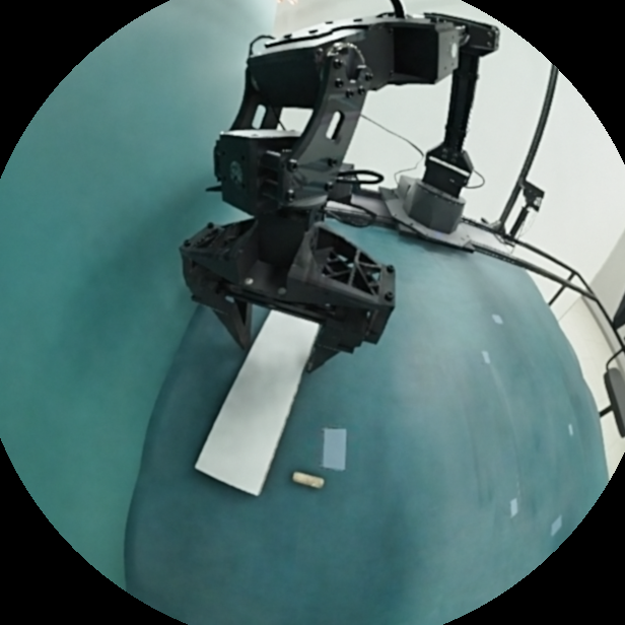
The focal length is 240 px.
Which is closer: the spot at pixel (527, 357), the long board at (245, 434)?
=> the long board at (245, 434)
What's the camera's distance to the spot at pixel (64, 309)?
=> 94 mm
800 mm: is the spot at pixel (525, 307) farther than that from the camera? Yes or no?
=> no
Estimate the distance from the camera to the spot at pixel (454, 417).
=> 199 mm
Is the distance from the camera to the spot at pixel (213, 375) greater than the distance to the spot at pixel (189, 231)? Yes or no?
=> no
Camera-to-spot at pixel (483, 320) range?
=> 300 mm
